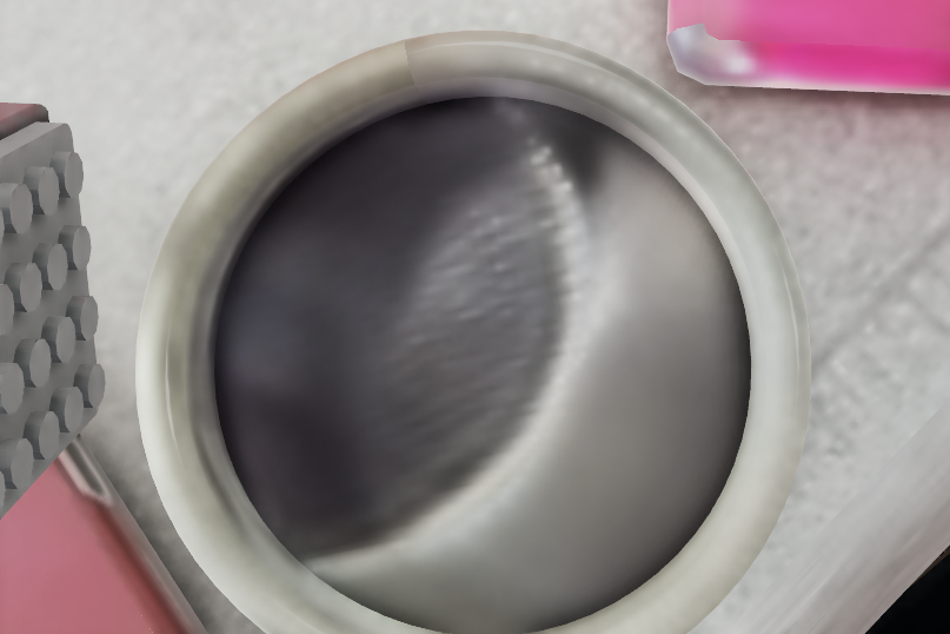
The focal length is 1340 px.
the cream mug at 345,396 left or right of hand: left
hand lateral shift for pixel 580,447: 0.7 cm to the left
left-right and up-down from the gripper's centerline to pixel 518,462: 1.3 cm to the left, 2.8 cm down
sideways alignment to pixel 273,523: 3.7 cm to the left
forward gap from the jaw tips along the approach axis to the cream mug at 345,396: 1.9 cm
